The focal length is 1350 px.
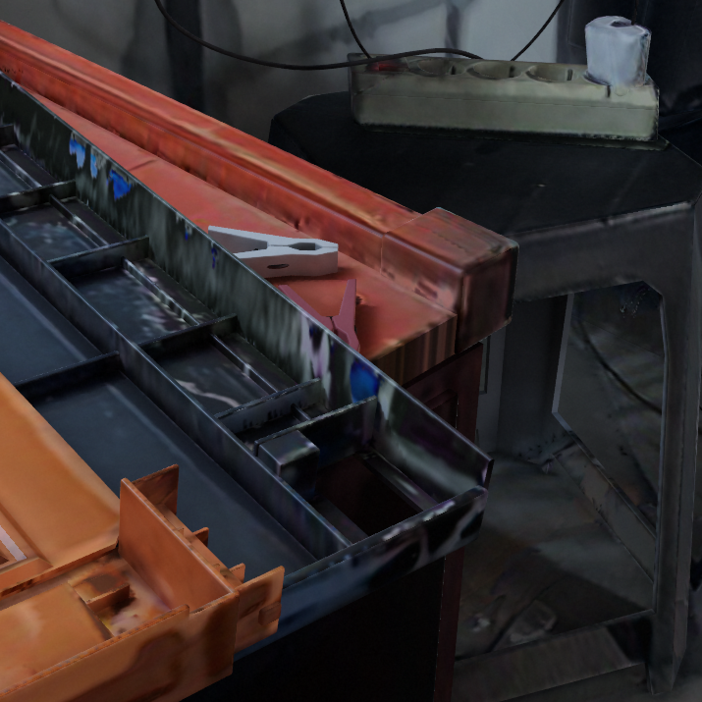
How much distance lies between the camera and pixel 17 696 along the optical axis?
0.28 metres

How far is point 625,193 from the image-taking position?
964 millimetres

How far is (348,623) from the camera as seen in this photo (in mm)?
538

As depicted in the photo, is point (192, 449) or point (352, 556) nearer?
point (352, 556)

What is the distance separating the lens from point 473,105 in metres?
1.02

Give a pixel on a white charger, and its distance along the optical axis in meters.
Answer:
(627, 50), 0.993 meters

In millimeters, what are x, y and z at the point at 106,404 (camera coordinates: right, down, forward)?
(-78, 17, 435)

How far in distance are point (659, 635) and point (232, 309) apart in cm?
77.8

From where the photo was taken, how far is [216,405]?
1.447 ft

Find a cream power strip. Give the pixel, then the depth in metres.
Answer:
[459, 92], 1.022 metres

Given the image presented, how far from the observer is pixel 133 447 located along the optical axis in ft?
1.37

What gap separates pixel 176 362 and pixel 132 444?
0.154ft

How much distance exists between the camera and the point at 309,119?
1.07 m

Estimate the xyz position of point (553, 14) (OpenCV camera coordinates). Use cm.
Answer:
(16.6, -27.7, 110.1)

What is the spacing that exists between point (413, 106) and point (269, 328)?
0.60 metres

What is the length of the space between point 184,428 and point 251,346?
0.06 m

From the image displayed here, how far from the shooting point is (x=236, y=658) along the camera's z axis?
1.156 ft

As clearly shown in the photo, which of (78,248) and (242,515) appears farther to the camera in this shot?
(78,248)

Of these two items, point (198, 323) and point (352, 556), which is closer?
point (352, 556)
